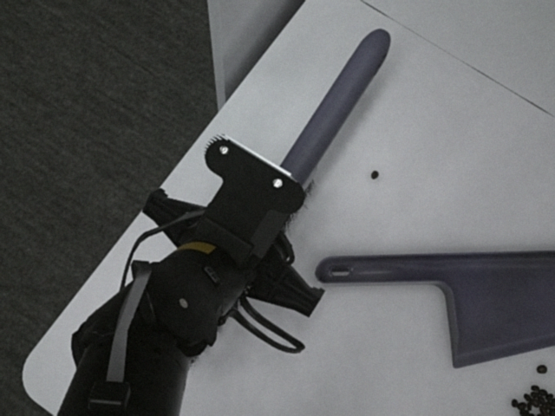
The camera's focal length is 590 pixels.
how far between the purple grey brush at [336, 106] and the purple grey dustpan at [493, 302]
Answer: roughly 28.8 centimetres
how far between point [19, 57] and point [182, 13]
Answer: roughly 43.6 centimetres
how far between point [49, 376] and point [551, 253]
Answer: roughly 55.4 centimetres
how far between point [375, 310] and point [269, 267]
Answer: roughly 21.3 centimetres
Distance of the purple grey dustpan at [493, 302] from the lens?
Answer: roughly 64.7 centimetres
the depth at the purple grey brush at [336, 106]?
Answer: roughly 54.5 centimetres
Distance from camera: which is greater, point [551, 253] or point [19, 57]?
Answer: point [19, 57]
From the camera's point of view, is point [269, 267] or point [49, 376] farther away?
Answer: point [49, 376]
